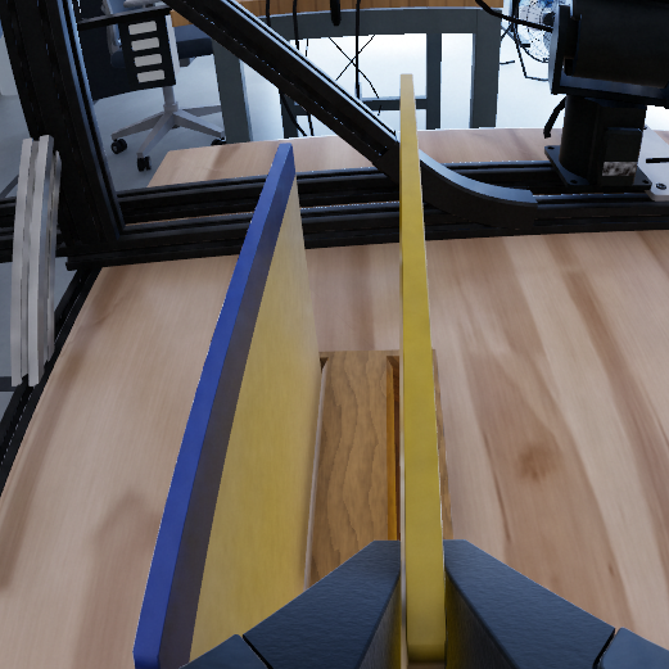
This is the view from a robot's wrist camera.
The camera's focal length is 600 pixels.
Tell me how far into the scene the spot at pixel (136, 84) sits, measured from the camera.
Answer:
Around 1411 mm
Is the spot at pixel (8, 632) or is the spot at pixel (352, 140) the farther one from the camera?
Answer:
The spot at pixel (352, 140)
Could you estimate how far the spot at pixel (130, 41) is from the camera?
Answer:
Around 1334 mm
What is the range offset of the spot at pixel (455, 310) behind the spot at pixel (253, 466)?
Answer:
Around 195 mm
How far does the spot at pixel (5, 624) lie from the point of view of this shot?
Answer:
Around 201 mm
